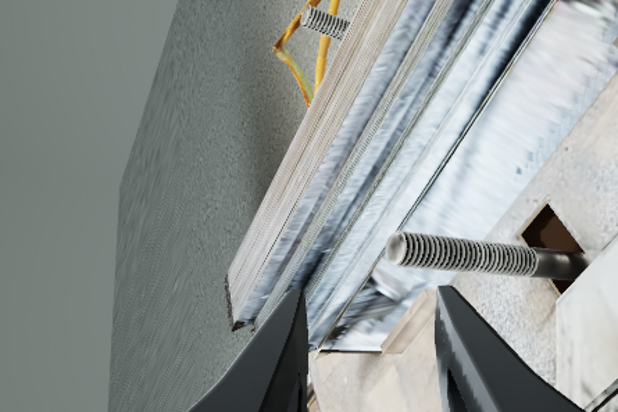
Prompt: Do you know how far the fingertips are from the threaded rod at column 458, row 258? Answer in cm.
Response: 8.8 centimetres

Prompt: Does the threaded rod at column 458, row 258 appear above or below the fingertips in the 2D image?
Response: above

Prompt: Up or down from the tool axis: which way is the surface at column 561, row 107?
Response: down

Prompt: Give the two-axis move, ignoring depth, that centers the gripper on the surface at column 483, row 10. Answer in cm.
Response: 4.4 centimetres to the right, 2.8 centimetres up

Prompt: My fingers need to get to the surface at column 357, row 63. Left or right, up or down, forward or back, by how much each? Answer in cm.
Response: 0.1 centimetres to the left, 0.1 centimetres up, 14.1 centimetres forward

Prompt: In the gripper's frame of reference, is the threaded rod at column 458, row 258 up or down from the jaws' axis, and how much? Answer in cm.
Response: 4.4 centimetres down

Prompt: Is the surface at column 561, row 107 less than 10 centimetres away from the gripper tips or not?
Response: no

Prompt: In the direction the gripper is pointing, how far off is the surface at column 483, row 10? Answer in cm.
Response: 11.8 centimetres

